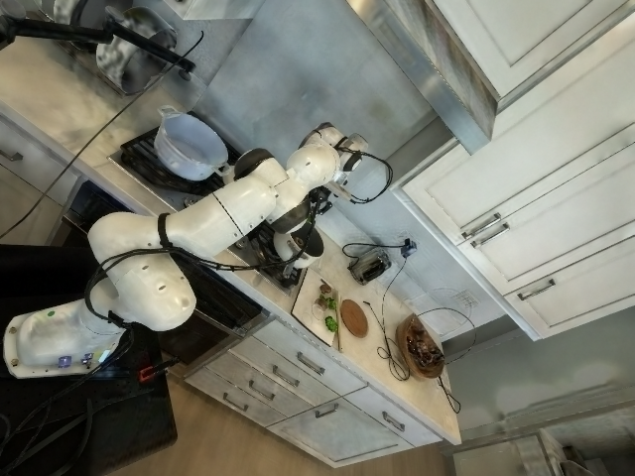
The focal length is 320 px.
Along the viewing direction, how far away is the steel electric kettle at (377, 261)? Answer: 5.2 feet.
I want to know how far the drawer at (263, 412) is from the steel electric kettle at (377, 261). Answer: 3.2 feet.
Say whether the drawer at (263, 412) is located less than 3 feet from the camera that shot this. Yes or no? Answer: No.
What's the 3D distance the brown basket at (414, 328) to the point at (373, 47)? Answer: 4.6 feet.
